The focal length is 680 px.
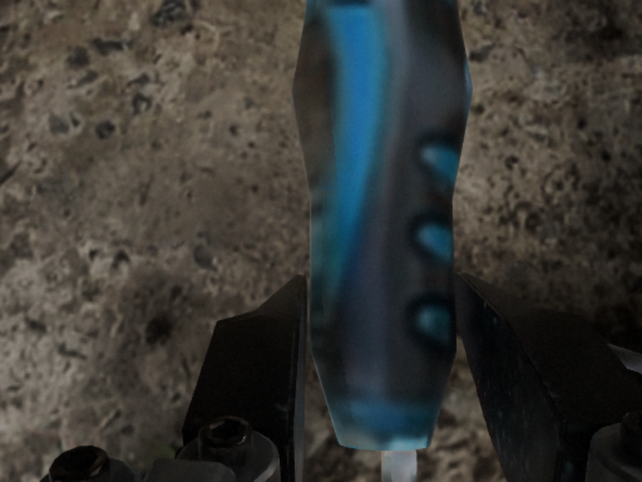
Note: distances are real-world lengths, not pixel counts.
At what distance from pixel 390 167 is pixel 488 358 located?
3.5cm

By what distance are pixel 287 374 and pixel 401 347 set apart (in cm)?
3.2

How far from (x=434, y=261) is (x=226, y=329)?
3.9 centimetres

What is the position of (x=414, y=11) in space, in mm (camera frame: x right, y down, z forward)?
(16, -39, 116)

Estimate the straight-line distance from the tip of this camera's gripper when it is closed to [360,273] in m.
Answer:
0.021

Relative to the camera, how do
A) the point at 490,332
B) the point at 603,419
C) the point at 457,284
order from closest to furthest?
the point at 603,419 → the point at 490,332 → the point at 457,284

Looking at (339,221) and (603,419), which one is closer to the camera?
(603,419)

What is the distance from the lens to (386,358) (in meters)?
0.109

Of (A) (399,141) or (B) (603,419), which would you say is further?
(A) (399,141)

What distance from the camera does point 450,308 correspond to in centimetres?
11.7

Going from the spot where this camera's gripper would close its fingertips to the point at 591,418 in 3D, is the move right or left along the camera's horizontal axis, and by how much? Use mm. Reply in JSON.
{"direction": "right", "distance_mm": 18}

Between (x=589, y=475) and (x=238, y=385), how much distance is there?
3.9 cm

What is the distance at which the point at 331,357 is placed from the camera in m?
0.114

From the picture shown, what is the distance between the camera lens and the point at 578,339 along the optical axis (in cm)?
9.0

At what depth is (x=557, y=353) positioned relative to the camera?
8.6cm

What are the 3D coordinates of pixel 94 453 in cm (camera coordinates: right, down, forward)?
(-2.1, 1.9, 6.2)

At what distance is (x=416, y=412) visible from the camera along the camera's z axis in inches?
4.41

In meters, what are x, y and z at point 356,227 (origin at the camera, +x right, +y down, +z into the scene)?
(0.006, -0.002, 0.113)

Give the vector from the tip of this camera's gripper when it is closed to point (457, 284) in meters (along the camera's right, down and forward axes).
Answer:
(0.014, -0.001, -0.005)

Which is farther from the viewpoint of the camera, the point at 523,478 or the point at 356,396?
the point at 356,396

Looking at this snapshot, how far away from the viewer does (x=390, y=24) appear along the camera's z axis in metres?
0.114

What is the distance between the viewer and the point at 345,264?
113 mm

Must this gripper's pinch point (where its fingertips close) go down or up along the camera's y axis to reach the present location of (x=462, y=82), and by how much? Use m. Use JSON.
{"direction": "up", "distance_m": 0.037}

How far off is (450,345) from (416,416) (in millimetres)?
13

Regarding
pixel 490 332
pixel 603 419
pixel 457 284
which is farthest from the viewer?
pixel 457 284

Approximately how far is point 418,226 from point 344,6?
4.0 cm

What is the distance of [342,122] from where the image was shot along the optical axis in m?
0.115
